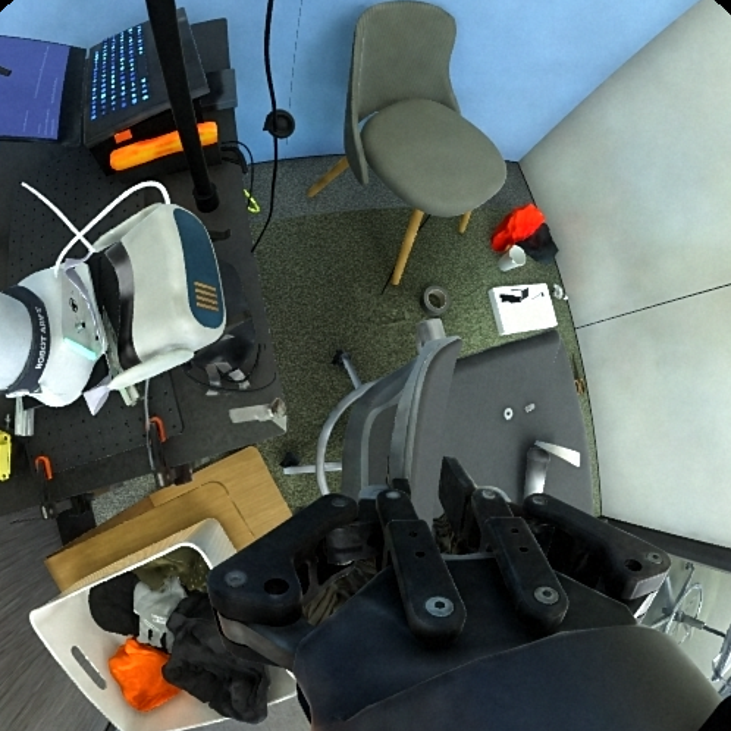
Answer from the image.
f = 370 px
[INFO] range the white plastic basket at pixel (62, 614) to the laptop at pixel (52, 125) (inches): 32.2
[INFO] estimated 3D distance, the chair at pixel (405, 147) to the orange cloth at pixel (147, 680) (inches): 56.0
[INFO] the red-orange cloth at pixel (510, 235) camera distance (inches): 57.1
[INFO] the white plastic basket at pixel (62, 614) depth from viewpoint (inches): 14.9
